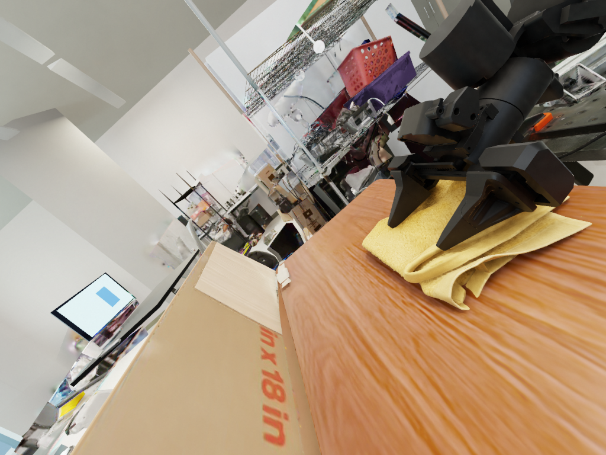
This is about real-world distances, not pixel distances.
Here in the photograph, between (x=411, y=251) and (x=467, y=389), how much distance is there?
0.144m

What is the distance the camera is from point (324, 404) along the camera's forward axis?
0.225 meters

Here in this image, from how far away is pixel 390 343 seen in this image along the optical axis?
0.226m

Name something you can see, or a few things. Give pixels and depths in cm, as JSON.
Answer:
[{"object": "light wood grain board", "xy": [241, 274], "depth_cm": 44.8}]

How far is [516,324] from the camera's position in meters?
0.172

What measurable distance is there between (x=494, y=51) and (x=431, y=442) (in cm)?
32.3

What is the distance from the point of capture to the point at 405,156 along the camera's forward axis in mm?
313

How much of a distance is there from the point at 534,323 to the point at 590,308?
31mm

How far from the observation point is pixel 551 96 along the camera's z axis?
0.820ft

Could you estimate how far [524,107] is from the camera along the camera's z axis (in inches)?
9.09

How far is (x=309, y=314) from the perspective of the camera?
34.6 centimetres

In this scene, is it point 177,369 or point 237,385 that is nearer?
point 177,369

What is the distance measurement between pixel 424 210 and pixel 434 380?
0.194 meters

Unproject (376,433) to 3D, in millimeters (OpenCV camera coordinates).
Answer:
(56, 158, 179)

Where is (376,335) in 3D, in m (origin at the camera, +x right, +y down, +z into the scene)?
(0.077, 0.113, 0.244)

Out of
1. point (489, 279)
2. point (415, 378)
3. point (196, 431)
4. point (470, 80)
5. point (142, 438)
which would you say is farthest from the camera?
point (470, 80)

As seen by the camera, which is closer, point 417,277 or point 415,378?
point 415,378

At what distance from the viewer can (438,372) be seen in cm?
18.2
